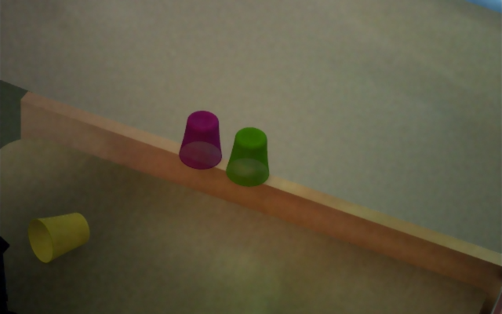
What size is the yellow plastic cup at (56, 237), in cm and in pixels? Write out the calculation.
True size ≈ 10.3 cm
Edge pixels: (30, 242), (89, 233)
Size in the image = √((89 - 30)² + (242 - 233)²) = 60 px
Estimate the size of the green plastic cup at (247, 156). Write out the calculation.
True size ≈ 10.4 cm
Edge pixels: (247, 127), (247, 186)
Size in the image = 186 - 127 = 59 px
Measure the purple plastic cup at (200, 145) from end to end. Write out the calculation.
True size ≈ 10.3 cm
Edge pixels: (200, 110), (200, 169)
Size in the image = 169 - 110 = 59 px
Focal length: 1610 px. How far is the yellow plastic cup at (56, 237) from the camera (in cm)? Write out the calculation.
Distance = focal length · true size / size in the image = 1610 · 10.3 / 60 = 276.4 cm
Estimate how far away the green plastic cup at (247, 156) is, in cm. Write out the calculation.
Distance = focal length · true size / size in the image = 1610 · 10.4 / 59 = 283.8 cm
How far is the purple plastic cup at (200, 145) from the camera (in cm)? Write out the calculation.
Distance = focal length · true size / size in the image = 1610 · 10.3 / 59 = 281.1 cm
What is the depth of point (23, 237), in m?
2.76
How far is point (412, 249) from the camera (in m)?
2.78
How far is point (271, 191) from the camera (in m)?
2.83
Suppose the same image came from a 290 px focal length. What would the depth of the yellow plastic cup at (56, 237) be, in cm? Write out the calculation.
Distance = focal length · true size / size in the image = 290 · 10.3 / 60 = 49.8 cm
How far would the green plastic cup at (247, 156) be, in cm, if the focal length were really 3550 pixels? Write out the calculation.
Distance = focal length · true size / size in the image = 3550 · 10.4 / 59 = 625.8 cm
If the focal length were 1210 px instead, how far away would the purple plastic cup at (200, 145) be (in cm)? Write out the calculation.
Distance = focal length · true size / size in the image = 1210 · 10.3 / 59 = 211.2 cm
